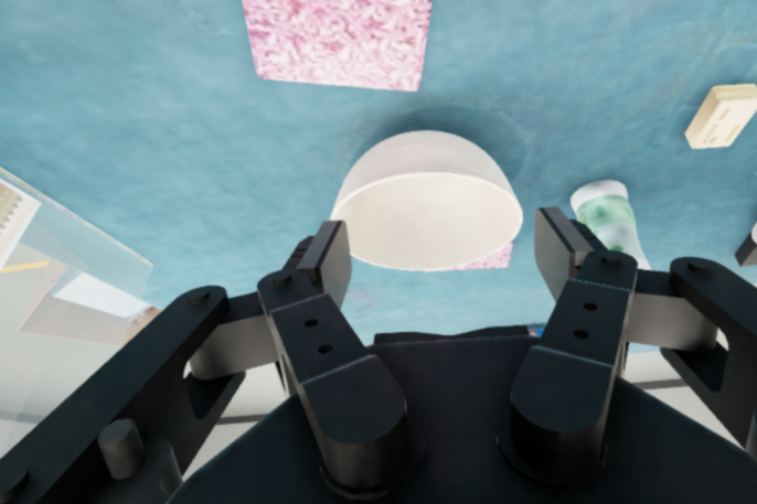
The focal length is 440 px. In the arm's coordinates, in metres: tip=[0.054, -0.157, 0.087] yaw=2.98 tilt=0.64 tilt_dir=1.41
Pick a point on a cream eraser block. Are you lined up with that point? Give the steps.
Cream eraser block: pixel (714, 124)
Where the gripper would land, going straight down: (427, 34)
Offset right in the picture: about 0.168 m
Offset up in the picture: about -0.066 m
Picture right, in the arm's axes = (cos(yaw), sin(yaw)) = (cos(2.98), sin(2.98)) = (-0.987, 0.161)
Picture up, in the arm's axes = (-sin(yaw), cos(yaw)) = (-0.161, -0.987)
Move = offset right * picture right + offset up * picture up = 0.168 * (-0.987, 0.161) + (-0.066) * (-0.161, -0.987) = (-0.155, 0.092) m
Target = tip + move = (0.054, -0.157) + (-0.155, 0.092) = (-0.101, -0.065) m
Length of the move = sqrt((-0.155)^2 + 0.092^2) = 0.180 m
Lined up (within 0.02 m)? 0.180 >= 0.02, so no
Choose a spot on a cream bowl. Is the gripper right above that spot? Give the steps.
Cream bowl: pixel (445, 224)
Where the gripper would land, going straight down: (427, 34)
Offset right in the picture: about 0.006 m
Offset up in the picture: about -0.143 m
Picture right, in the arm's axes = (cos(yaw), sin(yaw)) = (cos(2.98), sin(2.98)) = (-0.987, 0.161)
Picture up, in the arm's axes = (-sin(yaw), cos(yaw)) = (-0.161, -0.987)
Move = offset right * picture right + offset up * picture up = 0.006 * (-0.987, 0.161) + (-0.143) * (-0.161, -0.987) = (0.017, 0.142) m
Target = tip + move = (0.054, -0.157) + (0.017, 0.142) = (0.071, -0.015) m
Length of the move = sqrt(0.017^2 + 0.142^2) = 0.143 m
Lined up (within 0.02 m)? 0.143 >= 0.02, so no
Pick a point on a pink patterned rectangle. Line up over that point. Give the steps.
Pink patterned rectangle: pixel (313, 46)
Where the gripper would land, going straight down: (427, 34)
Offset right in the picture: about -0.057 m
Offset up in the picture: about -0.001 m
Picture right, in the arm's axes = (cos(yaw), sin(yaw)) = (cos(2.98), sin(2.98)) = (-0.987, 0.161)
Picture up, in the arm's axes = (-sin(yaw), cos(yaw)) = (-0.161, -0.987)
Move = offset right * picture right + offset up * picture up = -0.057 * (-0.987, 0.161) + (-0.001) * (-0.161, -0.987) = (0.056, -0.008) m
Target = tip + move = (0.054, -0.157) + (0.056, -0.008) = (0.110, -0.165) m
Length of the move = sqrt(0.056^2 + (-0.008)^2) = 0.057 m
Lined up before the move (within 0.02 m)? 0.057 >= 0.02, so no
